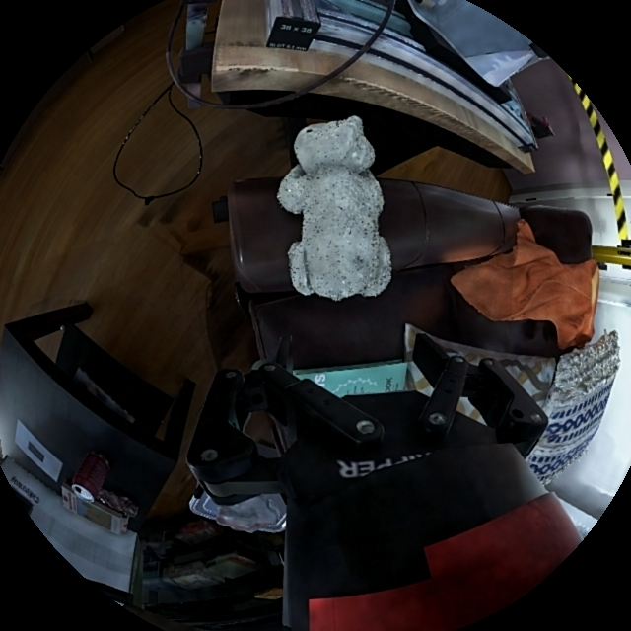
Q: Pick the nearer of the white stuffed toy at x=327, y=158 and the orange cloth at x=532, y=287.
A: the white stuffed toy
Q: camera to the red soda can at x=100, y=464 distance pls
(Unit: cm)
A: 31 centimeters
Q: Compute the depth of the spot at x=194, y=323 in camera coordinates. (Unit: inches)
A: 32 inches
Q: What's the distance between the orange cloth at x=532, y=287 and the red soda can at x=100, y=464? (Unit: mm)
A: 1038 millimeters
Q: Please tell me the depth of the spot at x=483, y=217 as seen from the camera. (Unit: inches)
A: 14 inches
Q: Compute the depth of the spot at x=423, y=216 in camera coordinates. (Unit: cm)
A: 28 centimeters
